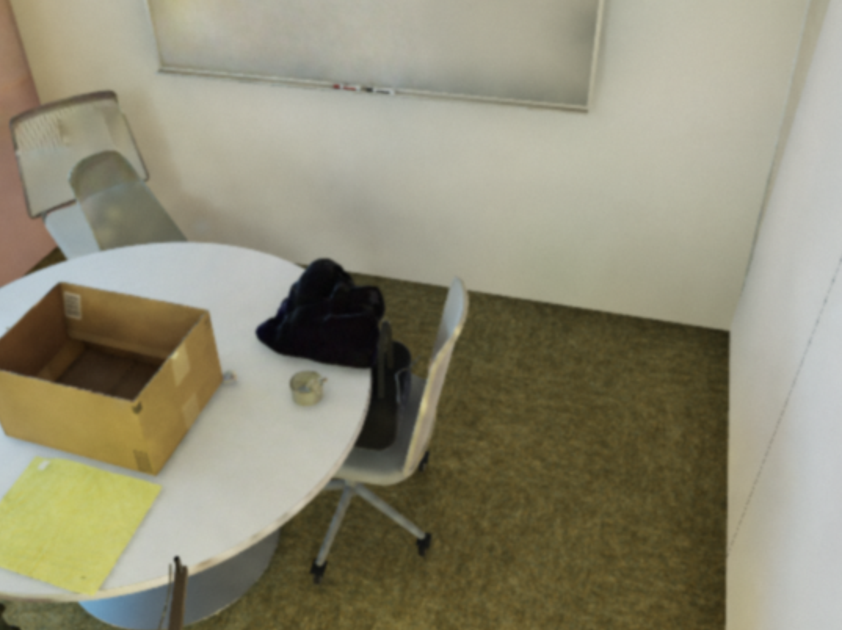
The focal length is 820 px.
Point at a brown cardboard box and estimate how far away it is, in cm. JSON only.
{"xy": [130, 405], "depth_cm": 190.5}
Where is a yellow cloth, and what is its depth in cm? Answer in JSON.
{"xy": [94, 516], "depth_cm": 196.1}
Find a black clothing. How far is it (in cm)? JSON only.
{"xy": [317, 328], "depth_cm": 236.7}
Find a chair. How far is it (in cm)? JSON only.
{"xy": [422, 406], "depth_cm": 216.4}
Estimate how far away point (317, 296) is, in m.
2.48
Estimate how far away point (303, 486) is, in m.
2.03
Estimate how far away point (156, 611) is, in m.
2.54
